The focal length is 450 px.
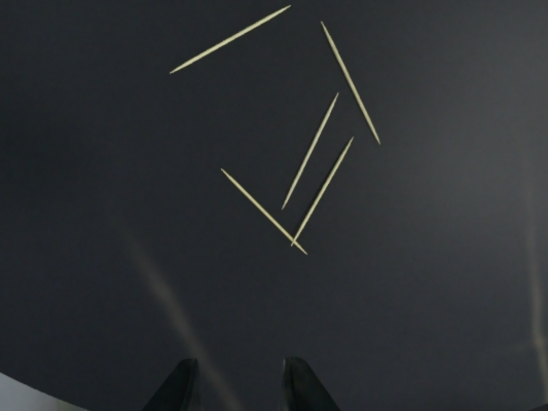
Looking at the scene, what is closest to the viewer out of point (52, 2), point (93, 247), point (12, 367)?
point (52, 2)

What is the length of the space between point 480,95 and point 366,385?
0.539 feet

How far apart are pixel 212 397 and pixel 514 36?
23.9 cm

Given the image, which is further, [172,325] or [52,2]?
[172,325]

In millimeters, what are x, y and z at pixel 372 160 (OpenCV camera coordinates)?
(47, -21, 219)

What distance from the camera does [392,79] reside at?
0.681ft

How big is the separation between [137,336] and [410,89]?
7.49 inches

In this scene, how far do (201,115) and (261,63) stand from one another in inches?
1.46

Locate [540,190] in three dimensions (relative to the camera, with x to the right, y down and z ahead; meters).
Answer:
(0.128, -0.007, 0.223)

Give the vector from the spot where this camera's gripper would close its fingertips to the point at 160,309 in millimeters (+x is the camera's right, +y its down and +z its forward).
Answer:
(-54, 20, 151)

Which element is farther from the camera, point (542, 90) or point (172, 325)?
point (172, 325)

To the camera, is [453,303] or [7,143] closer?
[7,143]

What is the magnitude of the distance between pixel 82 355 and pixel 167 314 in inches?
2.21

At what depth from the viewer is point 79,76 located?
20.7 cm

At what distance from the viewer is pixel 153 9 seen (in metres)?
0.20

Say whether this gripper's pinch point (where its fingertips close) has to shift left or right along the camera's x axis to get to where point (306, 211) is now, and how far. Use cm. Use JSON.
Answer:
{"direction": "right", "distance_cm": 2.4}

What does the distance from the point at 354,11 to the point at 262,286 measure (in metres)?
0.14

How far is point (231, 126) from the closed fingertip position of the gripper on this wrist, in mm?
143

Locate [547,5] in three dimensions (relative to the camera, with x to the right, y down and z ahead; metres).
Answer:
(0.117, -0.086, 0.199)

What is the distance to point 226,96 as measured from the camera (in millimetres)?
209

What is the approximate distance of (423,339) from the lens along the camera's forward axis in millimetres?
248

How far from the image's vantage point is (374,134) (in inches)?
8.39

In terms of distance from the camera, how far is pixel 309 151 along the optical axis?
215 millimetres

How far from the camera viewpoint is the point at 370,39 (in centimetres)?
20.2

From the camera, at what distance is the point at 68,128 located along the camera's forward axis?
21.4cm

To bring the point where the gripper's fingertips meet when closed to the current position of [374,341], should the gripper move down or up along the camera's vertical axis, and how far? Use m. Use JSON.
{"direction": "down", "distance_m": 0.037}

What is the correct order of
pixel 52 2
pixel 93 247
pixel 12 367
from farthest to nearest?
pixel 12 367 → pixel 93 247 → pixel 52 2
